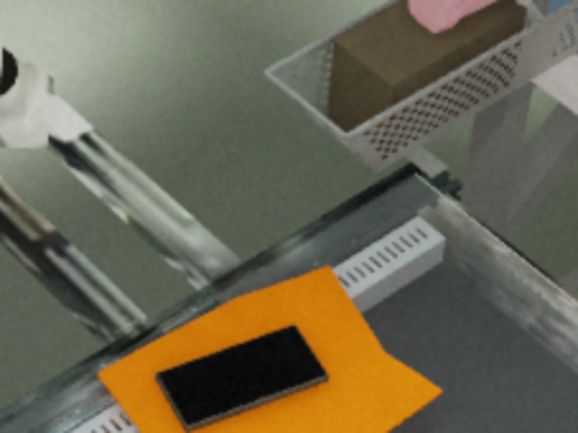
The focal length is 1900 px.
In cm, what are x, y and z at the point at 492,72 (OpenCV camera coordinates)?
(22.2, -15.7, 210.0)

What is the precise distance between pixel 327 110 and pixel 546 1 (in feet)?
1.088

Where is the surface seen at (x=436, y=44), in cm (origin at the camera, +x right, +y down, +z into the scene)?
(15.6, -18.3, 204.0)

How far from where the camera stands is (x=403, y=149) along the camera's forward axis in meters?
2.078

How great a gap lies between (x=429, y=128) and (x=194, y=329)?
374mm

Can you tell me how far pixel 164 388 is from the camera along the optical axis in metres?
1.837

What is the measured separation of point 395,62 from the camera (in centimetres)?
201.7

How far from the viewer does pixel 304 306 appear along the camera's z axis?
1.931m

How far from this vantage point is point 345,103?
2077mm

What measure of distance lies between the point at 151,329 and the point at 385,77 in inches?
14.26

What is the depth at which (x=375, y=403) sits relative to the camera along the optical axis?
1.850 metres

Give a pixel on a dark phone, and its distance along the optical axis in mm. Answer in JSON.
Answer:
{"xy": [258, 385], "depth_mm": 1845}

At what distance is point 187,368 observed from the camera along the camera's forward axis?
6.086 ft

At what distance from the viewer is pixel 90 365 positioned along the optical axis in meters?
1.876
